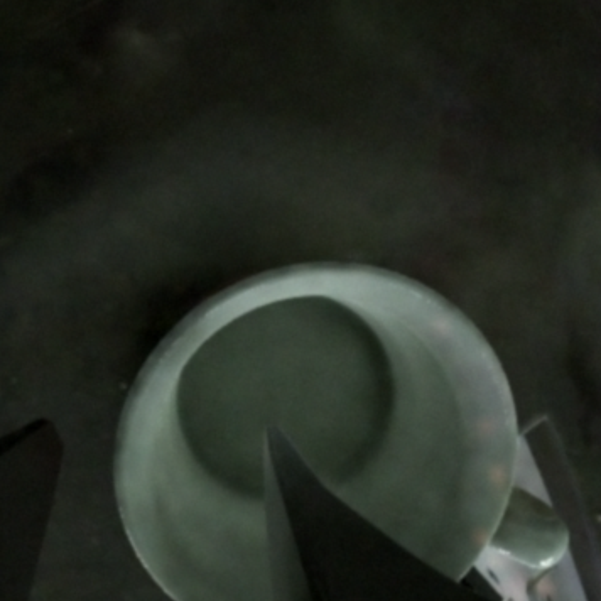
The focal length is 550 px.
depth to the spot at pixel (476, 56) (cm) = 21.3
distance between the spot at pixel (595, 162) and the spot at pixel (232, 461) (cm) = 20.2
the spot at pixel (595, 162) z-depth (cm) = 22.3
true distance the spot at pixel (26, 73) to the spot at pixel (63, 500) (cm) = 17.3
